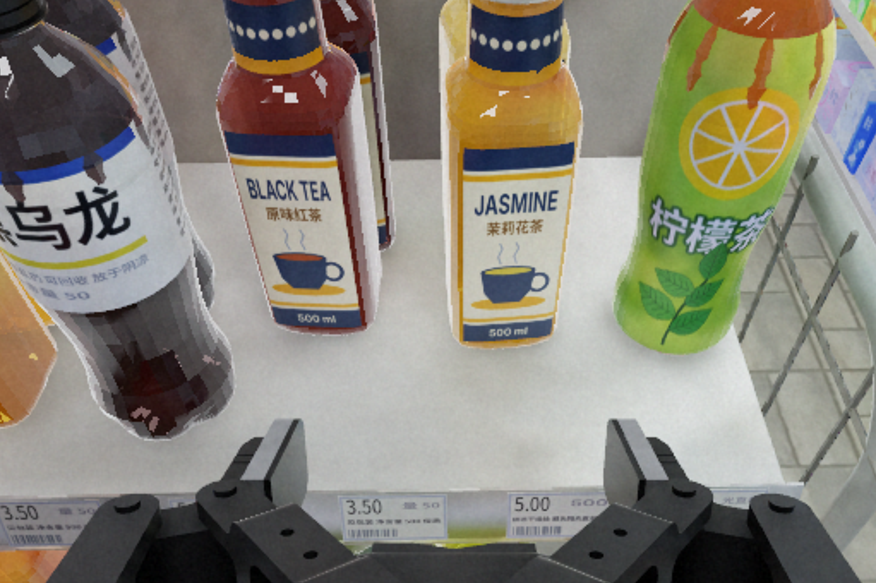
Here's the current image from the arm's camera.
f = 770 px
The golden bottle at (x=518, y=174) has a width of 5.7 cm.
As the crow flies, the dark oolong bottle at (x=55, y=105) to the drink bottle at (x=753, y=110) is 24.4 cm.
